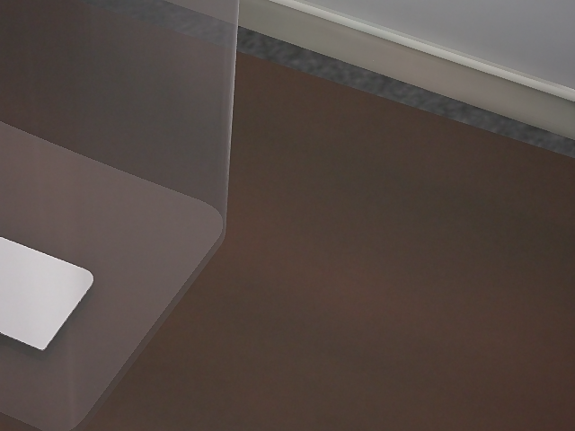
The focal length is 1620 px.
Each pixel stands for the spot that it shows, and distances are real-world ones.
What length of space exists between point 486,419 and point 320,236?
8.8 centimetres

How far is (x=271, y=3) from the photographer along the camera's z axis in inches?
69.27

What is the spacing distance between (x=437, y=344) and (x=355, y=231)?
0.054 metres

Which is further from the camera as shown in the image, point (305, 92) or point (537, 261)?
point (305, 92)

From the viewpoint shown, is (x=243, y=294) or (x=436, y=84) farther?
(x=436, y=84)

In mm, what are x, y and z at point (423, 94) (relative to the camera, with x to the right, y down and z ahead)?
(145, -129, 1726)

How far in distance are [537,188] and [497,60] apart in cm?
115.4

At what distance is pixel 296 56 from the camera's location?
176.7 cm

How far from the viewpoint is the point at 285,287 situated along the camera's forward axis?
50.2 centimetres

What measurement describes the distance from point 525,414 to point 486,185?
0.099 m

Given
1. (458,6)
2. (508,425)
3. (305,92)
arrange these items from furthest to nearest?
(458,6), (305,92), (508,425)

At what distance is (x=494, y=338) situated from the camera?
0.490 meters

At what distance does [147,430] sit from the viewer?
1.506 feet

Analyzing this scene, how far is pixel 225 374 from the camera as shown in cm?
47.5

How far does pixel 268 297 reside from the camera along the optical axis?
1.637ft

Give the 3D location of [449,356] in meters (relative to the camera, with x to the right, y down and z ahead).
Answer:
(0.048, 0.042, 0.484)

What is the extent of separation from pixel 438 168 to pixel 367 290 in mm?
64

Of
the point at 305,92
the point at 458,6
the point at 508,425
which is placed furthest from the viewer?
the point at 458,6

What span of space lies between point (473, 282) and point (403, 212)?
0.122 feet

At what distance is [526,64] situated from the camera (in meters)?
1.661

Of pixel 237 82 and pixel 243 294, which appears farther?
pixel 237 82

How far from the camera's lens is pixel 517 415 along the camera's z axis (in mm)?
468

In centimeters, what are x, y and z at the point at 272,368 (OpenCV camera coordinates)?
(-0.4, 4.5, 47.8)
